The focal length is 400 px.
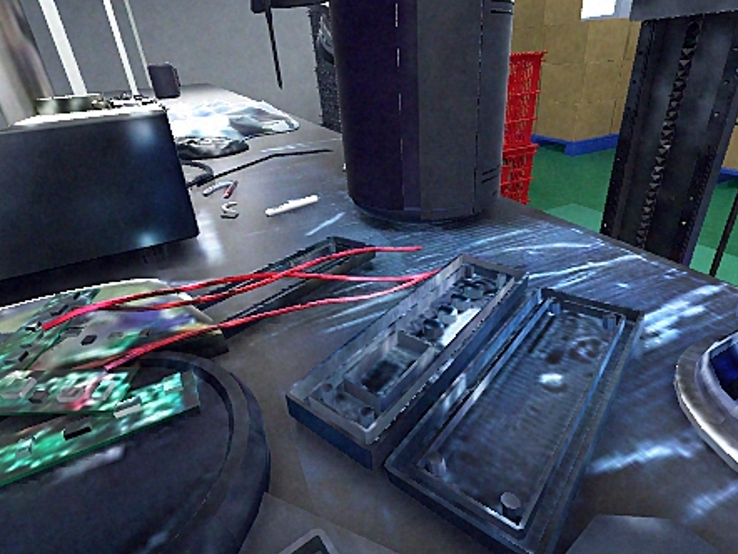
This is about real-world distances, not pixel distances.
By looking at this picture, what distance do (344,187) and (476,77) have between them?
169mm

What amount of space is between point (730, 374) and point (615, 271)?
0.092m

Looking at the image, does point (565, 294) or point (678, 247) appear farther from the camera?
point (678, 247)

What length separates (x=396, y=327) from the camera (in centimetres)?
15.9

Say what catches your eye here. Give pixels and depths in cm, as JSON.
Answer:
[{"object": "circuit board", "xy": [142, 411], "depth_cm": 12.2}, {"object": "dark plastic panel", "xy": [523, 433], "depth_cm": 11.7}]

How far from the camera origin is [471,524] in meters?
0.092

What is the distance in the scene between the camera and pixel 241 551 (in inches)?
3.77

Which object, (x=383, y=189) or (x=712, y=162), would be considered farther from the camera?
(x=712, y=162)

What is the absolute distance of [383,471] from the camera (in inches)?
4.53

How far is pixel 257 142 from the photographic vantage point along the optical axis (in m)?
0.615

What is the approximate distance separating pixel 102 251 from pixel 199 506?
0.584 feet

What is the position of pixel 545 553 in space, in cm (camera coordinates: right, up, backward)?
(3.7, -5.8, -8.6)

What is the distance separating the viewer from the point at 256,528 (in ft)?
0.328

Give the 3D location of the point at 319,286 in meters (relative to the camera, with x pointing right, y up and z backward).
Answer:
(-0.024, -0.004, -0.200)

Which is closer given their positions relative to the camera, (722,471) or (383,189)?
(722,471)

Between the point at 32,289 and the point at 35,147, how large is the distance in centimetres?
8.6

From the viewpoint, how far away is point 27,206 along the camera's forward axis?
0.198 meters

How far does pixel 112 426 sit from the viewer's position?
0.388 ft
